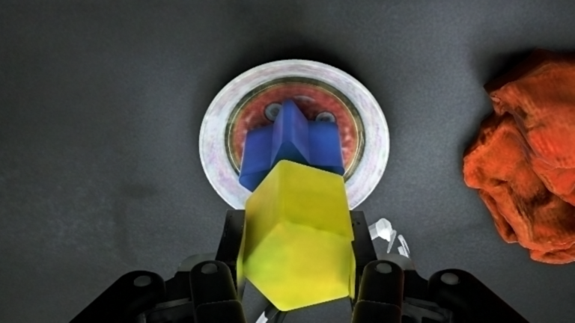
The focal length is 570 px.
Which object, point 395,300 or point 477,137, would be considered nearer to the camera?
point 395,300

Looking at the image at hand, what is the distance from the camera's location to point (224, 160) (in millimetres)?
269

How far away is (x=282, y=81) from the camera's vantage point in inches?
9.85

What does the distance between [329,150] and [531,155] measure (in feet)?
0.288

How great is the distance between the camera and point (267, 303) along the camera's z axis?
0.327 meters

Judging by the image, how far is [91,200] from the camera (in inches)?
11.41

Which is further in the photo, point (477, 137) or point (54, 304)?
point (54, 304)

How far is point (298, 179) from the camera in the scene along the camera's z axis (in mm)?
206

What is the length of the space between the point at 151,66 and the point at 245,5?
51 millimetres

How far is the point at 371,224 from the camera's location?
29.8 centimetres

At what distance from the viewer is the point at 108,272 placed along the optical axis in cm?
31.5

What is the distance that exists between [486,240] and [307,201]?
0.492ft

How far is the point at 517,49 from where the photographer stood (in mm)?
249

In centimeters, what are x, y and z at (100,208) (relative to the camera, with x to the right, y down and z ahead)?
(-9.7, 2.5, 29.3)

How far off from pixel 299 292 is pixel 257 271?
1.7cm

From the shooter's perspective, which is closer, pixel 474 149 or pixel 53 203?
pixel 474 149

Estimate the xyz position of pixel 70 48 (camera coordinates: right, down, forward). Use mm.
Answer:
(-96, -50, 249)
